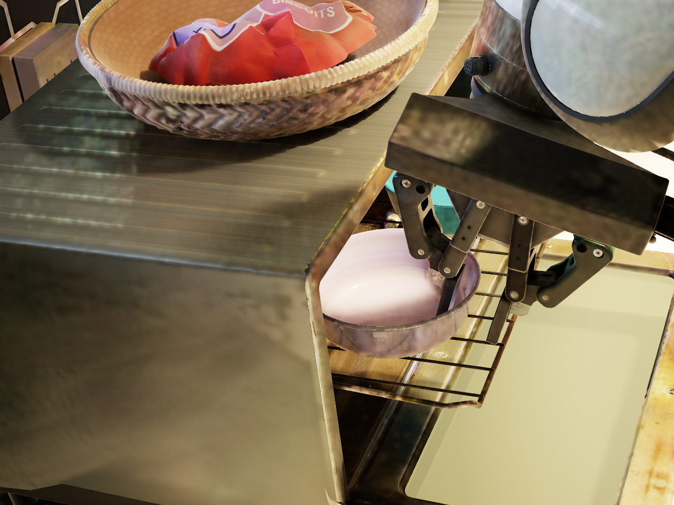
Report the depth value at the spot at pixel (x=254, y=97). (Unit: cm) Answer: 80.2 cm
The spot at pixel (x=218, y=40): more than 50 cm from the lens or not? Answer yes or no. Answer: Yes
Do you think the spot at pixel (x=592, y=148) or the spot at pixel (x=444, y=388) is closer to the camera? Answer: The spot at pixel (x=592, y=148)
